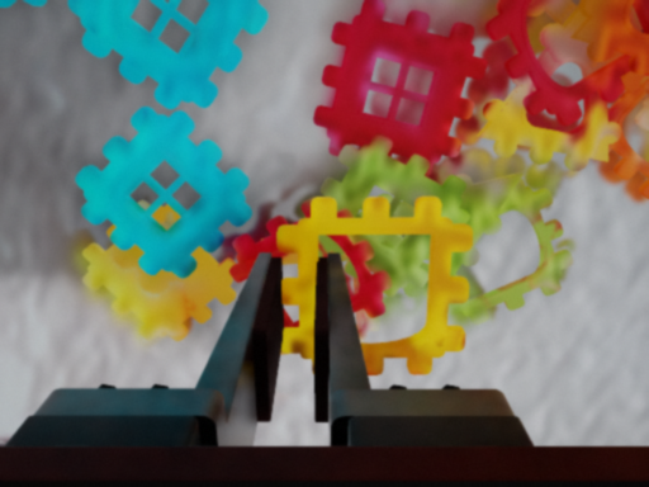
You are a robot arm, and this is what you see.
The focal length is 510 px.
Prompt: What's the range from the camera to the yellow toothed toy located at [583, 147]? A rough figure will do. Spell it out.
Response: Eighteen centimetres

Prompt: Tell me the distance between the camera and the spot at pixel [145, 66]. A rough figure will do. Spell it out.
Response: Eighteen centimetres

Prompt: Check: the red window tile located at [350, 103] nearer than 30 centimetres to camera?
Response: Yes

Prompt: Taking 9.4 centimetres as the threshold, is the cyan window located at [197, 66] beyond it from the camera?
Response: Yes

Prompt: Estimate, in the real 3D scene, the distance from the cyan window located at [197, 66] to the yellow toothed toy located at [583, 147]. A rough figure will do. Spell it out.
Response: Fourteen centimetres

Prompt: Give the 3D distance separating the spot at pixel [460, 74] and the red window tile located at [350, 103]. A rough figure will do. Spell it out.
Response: Four centimetres

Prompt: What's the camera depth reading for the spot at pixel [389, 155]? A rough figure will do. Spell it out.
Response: Nineteen centimetres

